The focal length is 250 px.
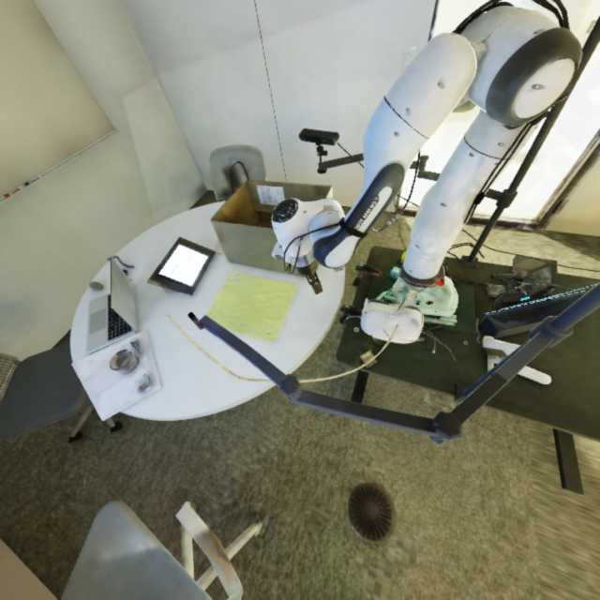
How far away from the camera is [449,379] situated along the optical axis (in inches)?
31.38

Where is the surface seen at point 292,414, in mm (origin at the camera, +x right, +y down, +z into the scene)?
(-48, 691, 1515)

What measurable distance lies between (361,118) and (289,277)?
1.668 metres

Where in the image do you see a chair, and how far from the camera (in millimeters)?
[139, 555], 859 millimeters

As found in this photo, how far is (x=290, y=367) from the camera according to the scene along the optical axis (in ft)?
3.079

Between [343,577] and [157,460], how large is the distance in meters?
1.109

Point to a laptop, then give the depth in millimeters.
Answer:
(102, 323), 1166 millimeters

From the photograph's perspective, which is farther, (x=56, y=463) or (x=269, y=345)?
(x=56, y=463)

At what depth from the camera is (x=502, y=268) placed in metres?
1.021

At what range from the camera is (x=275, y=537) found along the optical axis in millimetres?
1195

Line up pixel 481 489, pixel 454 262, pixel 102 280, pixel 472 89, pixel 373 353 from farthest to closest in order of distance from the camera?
pixel 102 280 → pixel 481 489 → pixel 454 262 → pixel 373 353 → pixel 472 89

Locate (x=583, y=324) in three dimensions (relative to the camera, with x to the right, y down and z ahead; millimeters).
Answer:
(947, 83, 842)

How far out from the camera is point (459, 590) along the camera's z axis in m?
1.027

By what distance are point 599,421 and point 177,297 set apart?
60.81 inches

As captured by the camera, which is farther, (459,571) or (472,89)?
(459,571)

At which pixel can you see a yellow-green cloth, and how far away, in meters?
(247, 307), 1.132 meters

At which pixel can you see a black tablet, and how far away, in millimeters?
(186,277), 1237 millimeters

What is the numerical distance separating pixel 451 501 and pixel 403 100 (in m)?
1.594

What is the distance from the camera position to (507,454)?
4.169 feet

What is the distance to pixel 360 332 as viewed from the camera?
936 millimetres

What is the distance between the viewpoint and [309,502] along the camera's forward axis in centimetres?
125.6
